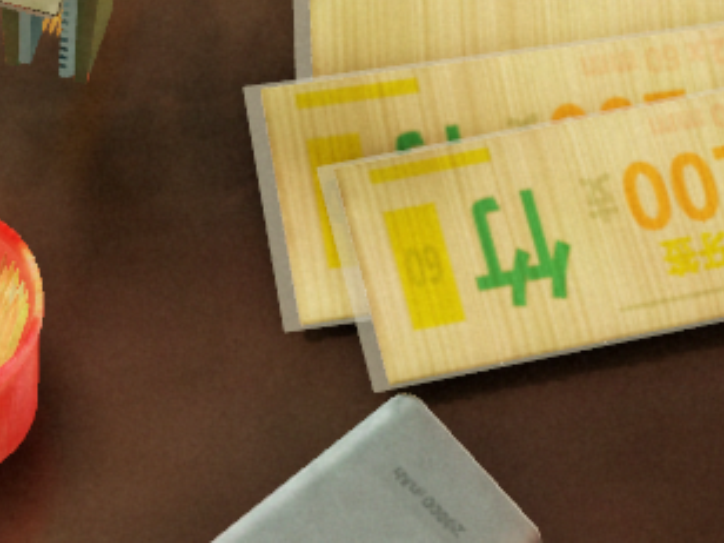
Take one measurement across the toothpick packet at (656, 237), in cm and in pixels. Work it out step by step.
Physical span ≈ 6.3 cm
Edge pixels: (630, 105), (675, 331)
Apparent span = √((675 − 630)² + (331 − 105)²) = 230 px
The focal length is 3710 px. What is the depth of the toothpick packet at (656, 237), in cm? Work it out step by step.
Depth = focal length × physical span / apparent span = 3710 × 6.3 / 230 = 101.6 cm
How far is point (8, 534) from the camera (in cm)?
94.7
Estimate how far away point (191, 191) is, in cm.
99.1
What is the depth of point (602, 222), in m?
0.97
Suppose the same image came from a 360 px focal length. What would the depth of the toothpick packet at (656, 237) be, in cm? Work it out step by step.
Depth = focal length × physical span / apparent span = 360 × 6.3 / 230 = 9.9 cm
